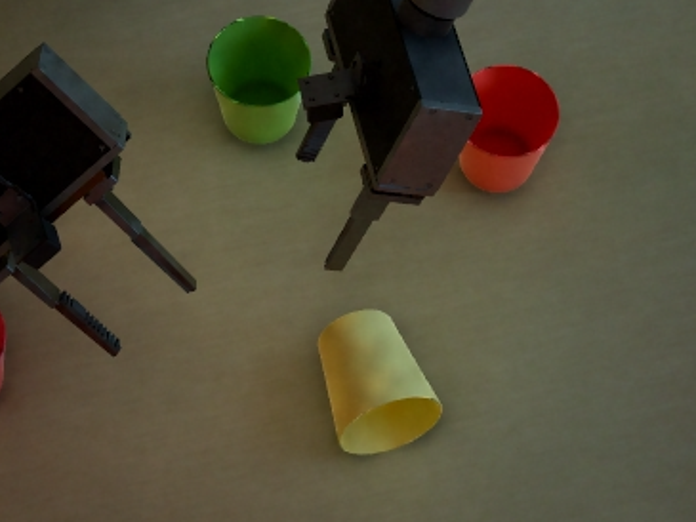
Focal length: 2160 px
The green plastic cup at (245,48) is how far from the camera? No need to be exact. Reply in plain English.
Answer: The camera is 1.6 m from the green plastic cup at (245,48).
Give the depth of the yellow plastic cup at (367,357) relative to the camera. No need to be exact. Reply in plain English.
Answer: It's roughly 1.5 m from the lens.
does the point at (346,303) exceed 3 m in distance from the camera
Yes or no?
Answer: no
